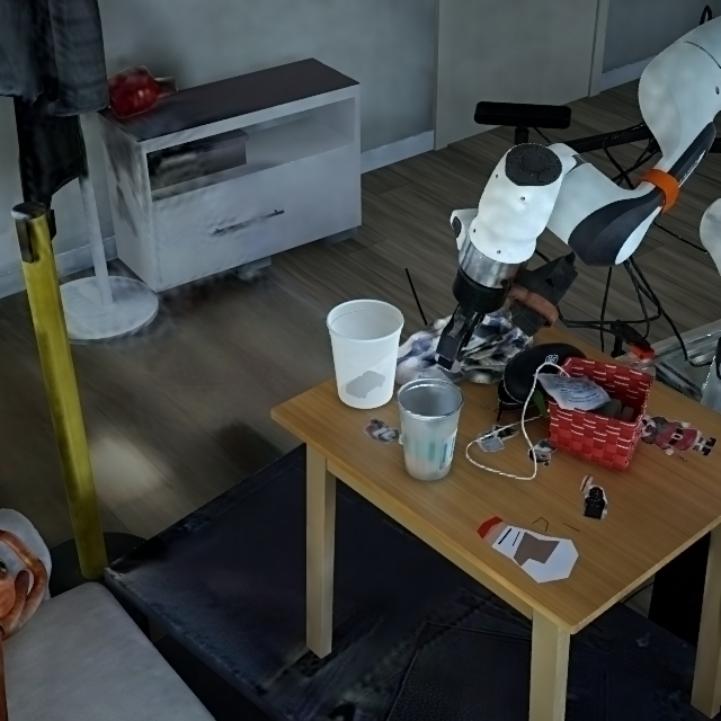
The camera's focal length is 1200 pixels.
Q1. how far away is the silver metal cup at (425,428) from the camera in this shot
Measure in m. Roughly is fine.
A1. roughly 1.6 metres

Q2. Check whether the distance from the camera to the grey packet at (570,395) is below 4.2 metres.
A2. yep

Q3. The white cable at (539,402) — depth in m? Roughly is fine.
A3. roughly 1.7 metres

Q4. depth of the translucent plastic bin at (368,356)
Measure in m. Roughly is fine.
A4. roughly 1.8 metres

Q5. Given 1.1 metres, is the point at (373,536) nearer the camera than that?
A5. nope

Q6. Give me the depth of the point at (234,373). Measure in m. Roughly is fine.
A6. roughly 3.6 metres

